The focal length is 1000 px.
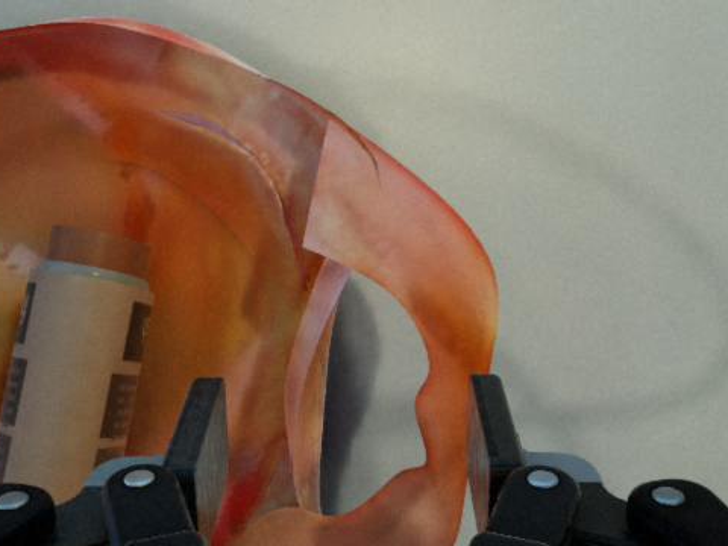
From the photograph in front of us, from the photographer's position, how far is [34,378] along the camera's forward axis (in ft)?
0.84

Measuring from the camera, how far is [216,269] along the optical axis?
0.31m

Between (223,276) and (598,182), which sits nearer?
(223,276)

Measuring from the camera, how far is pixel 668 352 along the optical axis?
1.095ft

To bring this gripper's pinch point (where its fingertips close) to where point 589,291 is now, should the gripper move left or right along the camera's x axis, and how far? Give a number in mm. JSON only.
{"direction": "right", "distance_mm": 78}

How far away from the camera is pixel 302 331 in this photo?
0.864ft

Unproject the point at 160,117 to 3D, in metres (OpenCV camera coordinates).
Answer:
(-0.059, -0.045, 0.290)

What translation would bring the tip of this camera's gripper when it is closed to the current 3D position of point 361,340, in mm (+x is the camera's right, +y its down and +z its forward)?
(3, -8, 108)

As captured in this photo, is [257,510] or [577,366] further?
[577,366]

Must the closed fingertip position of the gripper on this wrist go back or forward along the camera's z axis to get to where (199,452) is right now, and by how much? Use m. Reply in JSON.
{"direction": "back", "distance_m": 0.036}

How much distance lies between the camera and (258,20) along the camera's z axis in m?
0.31

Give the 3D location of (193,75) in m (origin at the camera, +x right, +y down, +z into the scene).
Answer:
(-0.048, -0.056, 0.284)

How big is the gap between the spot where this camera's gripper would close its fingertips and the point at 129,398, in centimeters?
9.3

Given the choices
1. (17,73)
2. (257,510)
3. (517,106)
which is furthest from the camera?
(517,106)

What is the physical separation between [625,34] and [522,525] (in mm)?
231

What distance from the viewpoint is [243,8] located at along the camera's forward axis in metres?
0.31

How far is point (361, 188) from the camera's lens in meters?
0.26

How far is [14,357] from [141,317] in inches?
1.37

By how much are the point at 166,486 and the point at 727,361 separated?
0.24 meters

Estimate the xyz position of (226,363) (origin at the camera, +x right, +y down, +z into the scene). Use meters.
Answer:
(-0.042, 0.028, 0.308)

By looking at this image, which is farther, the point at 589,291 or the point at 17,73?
the point at 589,291

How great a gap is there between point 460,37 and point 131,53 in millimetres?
107

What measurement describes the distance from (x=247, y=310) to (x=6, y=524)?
165mm

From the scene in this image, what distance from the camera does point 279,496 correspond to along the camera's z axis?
0.30m

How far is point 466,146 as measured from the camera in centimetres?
32.4

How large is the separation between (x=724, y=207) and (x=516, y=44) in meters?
0.09

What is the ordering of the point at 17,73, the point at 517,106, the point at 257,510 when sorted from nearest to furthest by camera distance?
the point at 17,73 < the point at 257,510 < the point at 517,106
